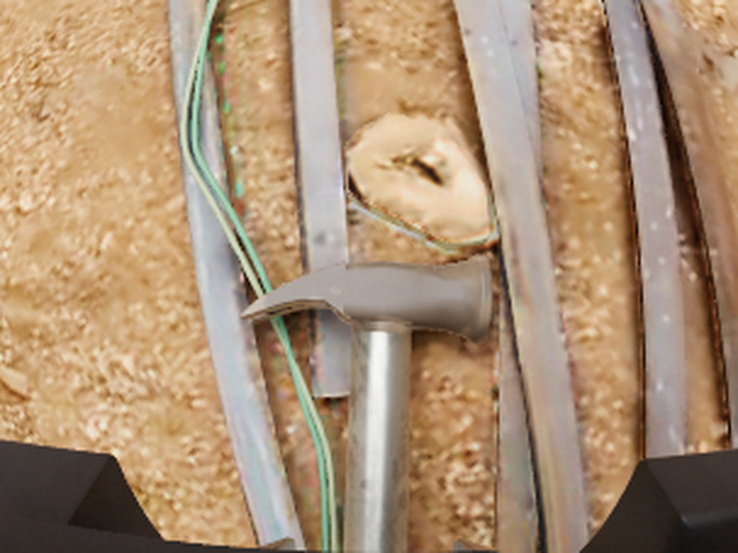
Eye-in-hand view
How wide is the tan stone at <432, 181>, so I know how far to open the claw, in centimetres? 4cm
How far away does the tan stone at <432, 181> sit from the point where this was shot, in centimetres? 21cm
If I drew a straight line from the long metal strip at <661, 403> to the tan stone at <432, 181>, how long would it be, in centimetres? 13cm
Longest visible extent of the tan stone at <432, 181>, in centimetres? 6cm
